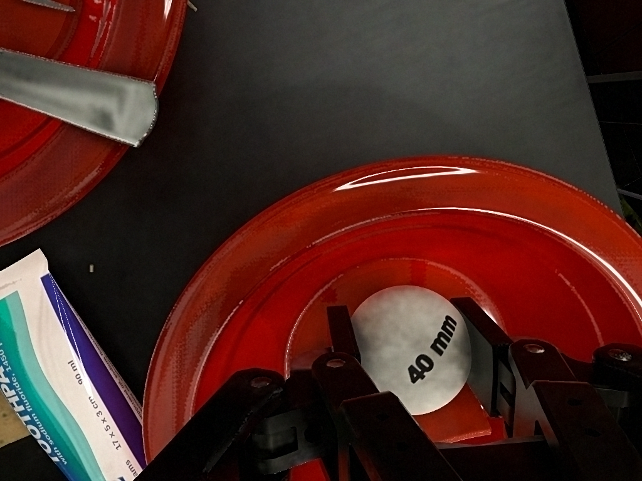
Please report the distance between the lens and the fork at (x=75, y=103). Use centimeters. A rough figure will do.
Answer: Around 12 cm.
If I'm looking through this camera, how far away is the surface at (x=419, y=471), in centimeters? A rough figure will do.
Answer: Around 8 cm.
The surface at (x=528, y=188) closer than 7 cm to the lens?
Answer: No.
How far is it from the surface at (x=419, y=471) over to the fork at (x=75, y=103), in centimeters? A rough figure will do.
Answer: Around 11 cm.
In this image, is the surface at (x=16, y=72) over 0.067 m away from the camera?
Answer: Yes.
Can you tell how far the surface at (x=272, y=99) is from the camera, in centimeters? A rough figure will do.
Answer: Around 18 cm.
